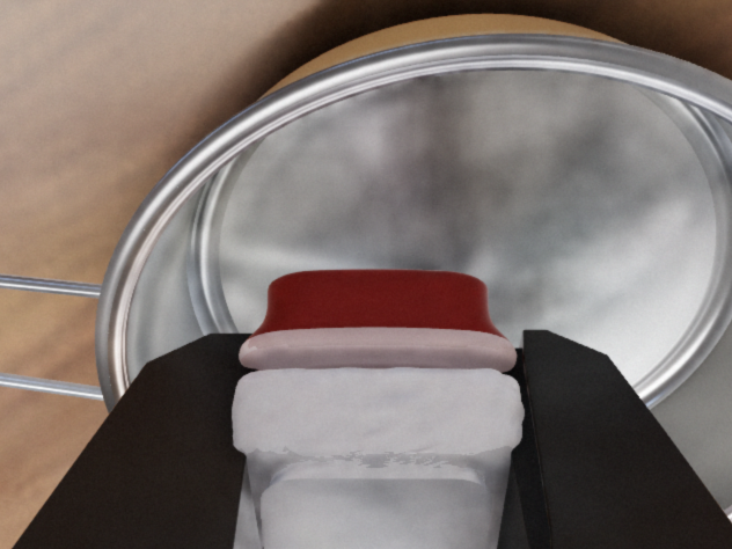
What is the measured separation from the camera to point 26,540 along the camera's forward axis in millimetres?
61

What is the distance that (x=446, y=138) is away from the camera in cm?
11.3

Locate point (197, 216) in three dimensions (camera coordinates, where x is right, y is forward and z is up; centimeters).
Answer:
(-2.6, 12.1, 0.9)

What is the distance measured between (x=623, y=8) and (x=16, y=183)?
0.093 metres

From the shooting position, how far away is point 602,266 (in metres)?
0.127

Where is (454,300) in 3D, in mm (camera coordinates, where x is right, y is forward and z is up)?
(9, 77, -3)

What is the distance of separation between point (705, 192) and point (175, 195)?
0.079 meters

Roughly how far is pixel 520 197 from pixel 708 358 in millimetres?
47

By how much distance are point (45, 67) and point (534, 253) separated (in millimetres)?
78

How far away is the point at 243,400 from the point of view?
7.1cm

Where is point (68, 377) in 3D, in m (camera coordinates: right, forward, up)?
(-0.056, 0.147, -0.019)

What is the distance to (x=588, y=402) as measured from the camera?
7.3 centimetres

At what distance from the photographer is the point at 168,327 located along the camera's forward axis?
0.394 feet

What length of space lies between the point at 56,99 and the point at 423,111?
2.08 inches

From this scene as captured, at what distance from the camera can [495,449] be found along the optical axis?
6.7cm

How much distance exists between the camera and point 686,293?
13.0cm

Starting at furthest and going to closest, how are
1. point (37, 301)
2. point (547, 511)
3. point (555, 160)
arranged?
point (37, 301) → point (555, 160) → point (547, 511)

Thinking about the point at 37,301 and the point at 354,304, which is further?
the point at 37,301

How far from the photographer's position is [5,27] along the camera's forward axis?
0.106 metres

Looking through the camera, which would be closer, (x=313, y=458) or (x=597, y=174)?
(x=313, y=458)

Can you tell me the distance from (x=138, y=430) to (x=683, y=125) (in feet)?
0.280

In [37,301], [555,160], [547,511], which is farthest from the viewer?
[37,301]

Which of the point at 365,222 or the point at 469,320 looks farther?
the point at 365,222
